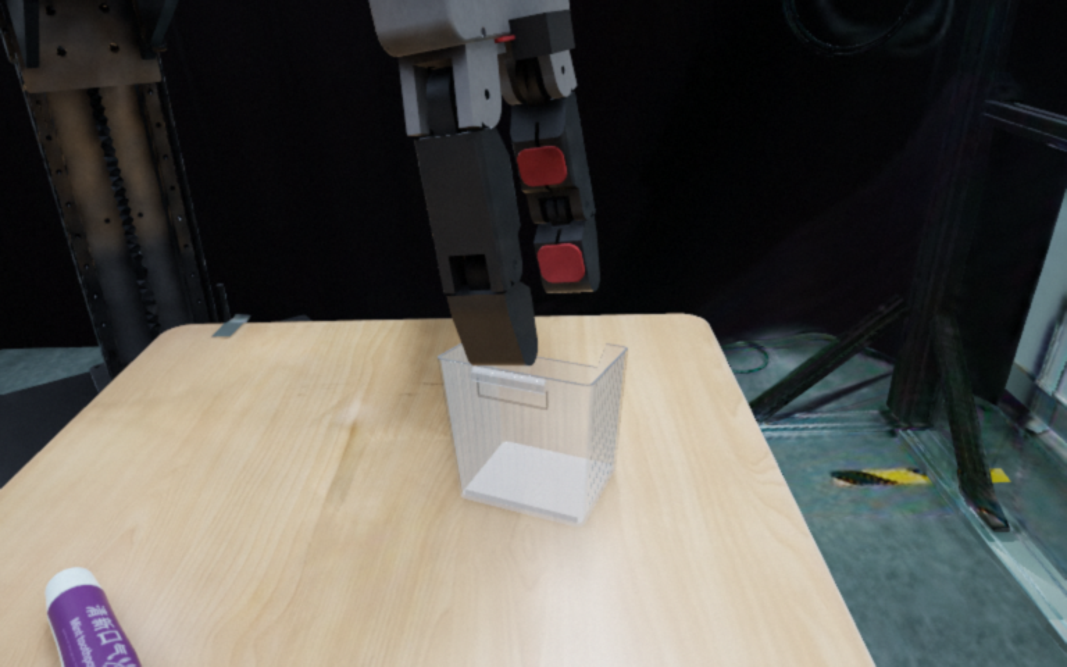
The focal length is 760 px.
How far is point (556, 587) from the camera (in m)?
0.471
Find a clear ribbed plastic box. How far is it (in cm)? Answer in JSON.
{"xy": [507, 457], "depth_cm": 51.6}
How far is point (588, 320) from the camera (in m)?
0.828
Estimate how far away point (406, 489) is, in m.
0.563
